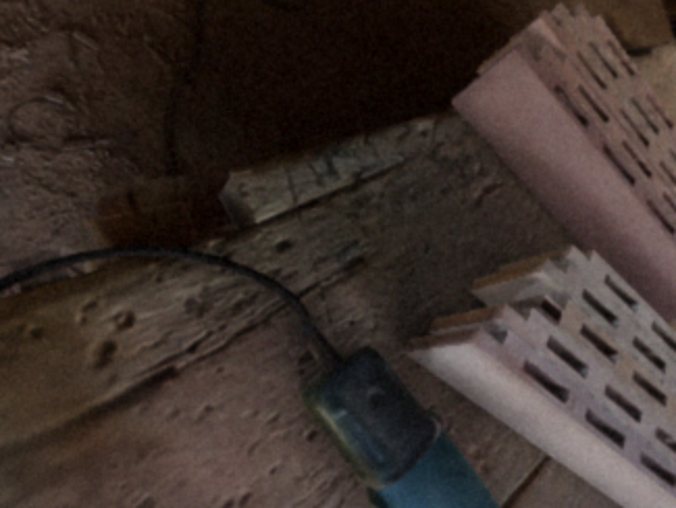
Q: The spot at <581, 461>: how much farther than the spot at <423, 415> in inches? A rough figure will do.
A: Roughly 3 inches.
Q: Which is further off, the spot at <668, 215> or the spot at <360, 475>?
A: The spot at <668, 215>.
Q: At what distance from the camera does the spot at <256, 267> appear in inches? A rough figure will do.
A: Roughly 12 inches.
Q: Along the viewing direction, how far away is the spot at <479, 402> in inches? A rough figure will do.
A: Roughly 14 inches.
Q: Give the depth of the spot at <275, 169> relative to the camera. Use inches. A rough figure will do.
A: Roughly 13 inches.
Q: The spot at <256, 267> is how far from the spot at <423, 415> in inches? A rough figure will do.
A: Roughly 6 inches.
